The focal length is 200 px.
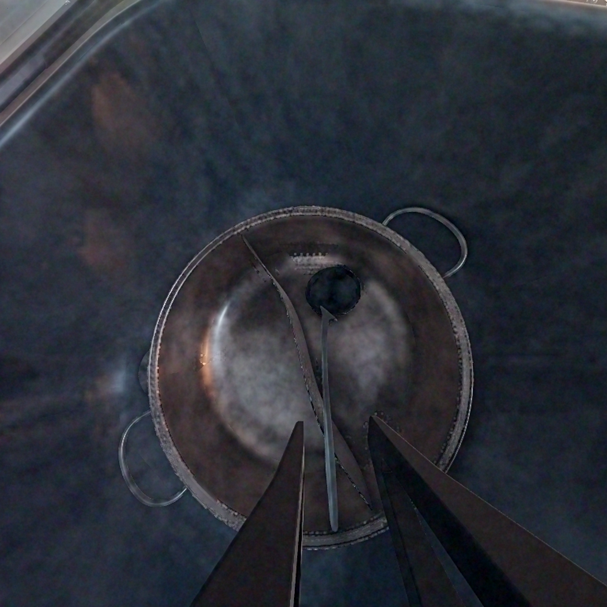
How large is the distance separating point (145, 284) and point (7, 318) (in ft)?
0.330

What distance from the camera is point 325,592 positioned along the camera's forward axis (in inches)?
7.10

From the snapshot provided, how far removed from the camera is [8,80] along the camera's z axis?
12.6cm

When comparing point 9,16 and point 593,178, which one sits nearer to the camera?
point 593,178

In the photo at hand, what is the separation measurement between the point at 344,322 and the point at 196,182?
24.5 cm

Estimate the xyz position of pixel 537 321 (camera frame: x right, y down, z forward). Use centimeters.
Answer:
(18.6, 1.4, 15.6)

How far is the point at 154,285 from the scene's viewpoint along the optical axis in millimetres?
253

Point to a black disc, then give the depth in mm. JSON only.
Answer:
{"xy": [345, 287], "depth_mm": 255}

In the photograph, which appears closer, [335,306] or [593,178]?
[593,178]

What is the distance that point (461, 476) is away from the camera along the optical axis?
0.481 ft

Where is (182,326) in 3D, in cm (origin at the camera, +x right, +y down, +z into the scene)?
(-14.4, 2.7, 23.2)

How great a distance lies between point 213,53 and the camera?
0.159 meters

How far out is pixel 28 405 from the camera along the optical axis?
0.194 meters

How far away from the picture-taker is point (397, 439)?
2.62 inches

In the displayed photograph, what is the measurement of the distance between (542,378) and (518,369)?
0.019 m

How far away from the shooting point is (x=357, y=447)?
0.212 metres

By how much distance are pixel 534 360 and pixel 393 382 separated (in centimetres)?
11.6
